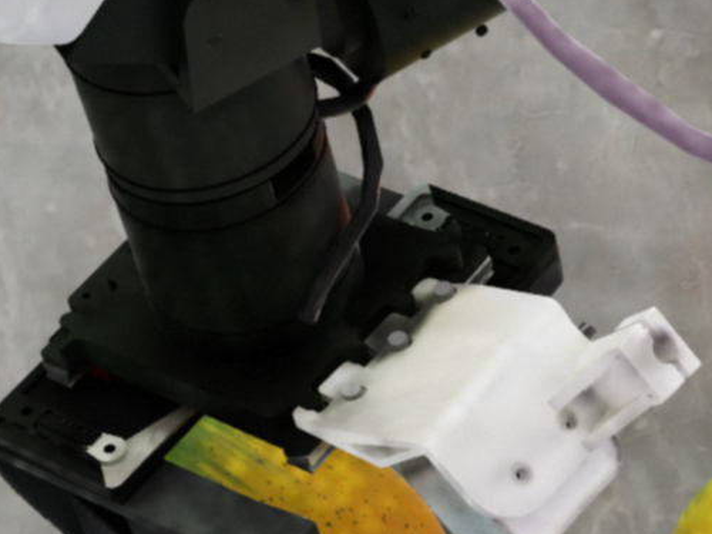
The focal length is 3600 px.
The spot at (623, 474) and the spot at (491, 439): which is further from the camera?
spot at (623, 474)
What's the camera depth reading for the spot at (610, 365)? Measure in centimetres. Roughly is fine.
90
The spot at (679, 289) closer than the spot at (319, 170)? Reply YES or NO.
NO.
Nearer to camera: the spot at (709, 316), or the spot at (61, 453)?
spot at (61, 453)
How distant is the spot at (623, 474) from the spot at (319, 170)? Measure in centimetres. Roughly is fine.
22
